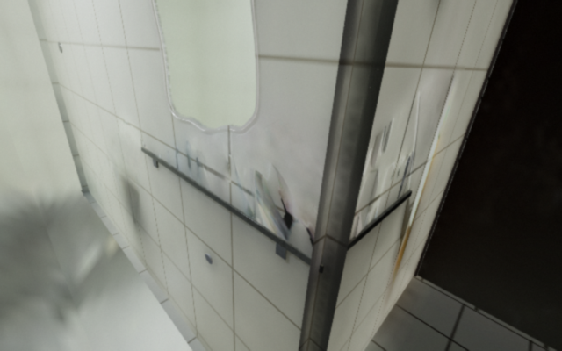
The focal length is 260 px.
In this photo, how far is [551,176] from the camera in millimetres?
1128

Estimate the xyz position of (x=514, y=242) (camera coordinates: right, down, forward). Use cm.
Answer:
(113.8, 32.8, 128.0)

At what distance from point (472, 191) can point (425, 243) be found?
0.408 meters

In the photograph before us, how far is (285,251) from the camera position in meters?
0.571

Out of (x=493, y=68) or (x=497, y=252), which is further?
(x=497, y=252)

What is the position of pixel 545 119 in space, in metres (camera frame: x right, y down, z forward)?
(1.105, -0.233, 1.095)

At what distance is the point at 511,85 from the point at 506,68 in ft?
0.260

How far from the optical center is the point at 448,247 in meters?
1.500

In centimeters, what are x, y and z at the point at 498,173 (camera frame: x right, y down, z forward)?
(103.7, -1.0, 125.2)

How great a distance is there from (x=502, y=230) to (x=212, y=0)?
5.197ft

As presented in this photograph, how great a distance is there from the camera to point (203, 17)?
1.871ft

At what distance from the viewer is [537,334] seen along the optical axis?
1.312 metres

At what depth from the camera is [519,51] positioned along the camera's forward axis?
43.16 inches

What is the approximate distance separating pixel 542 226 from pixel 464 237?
317mm

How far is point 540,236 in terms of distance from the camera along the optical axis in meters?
1.206

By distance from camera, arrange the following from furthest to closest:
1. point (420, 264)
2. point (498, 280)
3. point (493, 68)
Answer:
point (420, 264) → point (498, 280) → point (493, 68)

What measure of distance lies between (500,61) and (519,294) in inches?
44.69

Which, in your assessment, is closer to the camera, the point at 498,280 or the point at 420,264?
the point at 498,280

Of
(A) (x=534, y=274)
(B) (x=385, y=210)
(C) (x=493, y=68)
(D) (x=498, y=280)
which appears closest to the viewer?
(B) (x=385, y=210)

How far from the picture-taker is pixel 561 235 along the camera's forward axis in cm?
115.5

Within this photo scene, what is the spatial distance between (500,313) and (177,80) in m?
1.895

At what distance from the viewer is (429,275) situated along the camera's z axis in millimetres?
1619

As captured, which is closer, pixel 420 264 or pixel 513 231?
pixel 513 231
